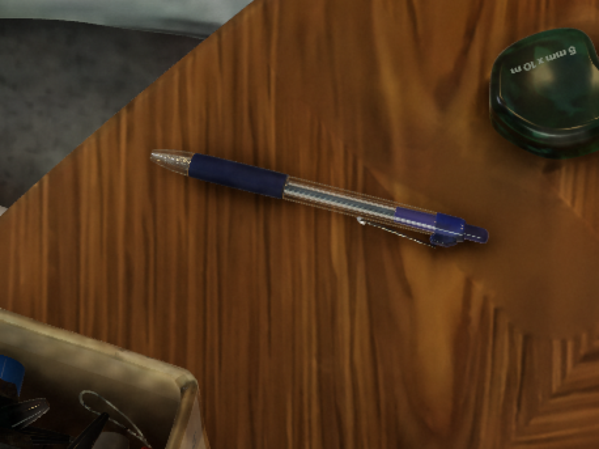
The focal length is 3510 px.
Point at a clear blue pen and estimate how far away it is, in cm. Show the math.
Pixel: (442, 227)
Edge pixels: (150, 157), (485, 242)
Span in the image = sqrt((485 - 150)^2 + (242 - 157)^2) = 346 px
True span: about 14.0 cm
Depth = focal length * true span / span in the image = 3510 * 14.0 / 346 = 142.0 cm
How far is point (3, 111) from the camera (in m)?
1.94
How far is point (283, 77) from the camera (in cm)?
144.6
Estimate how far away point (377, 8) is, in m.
1.46
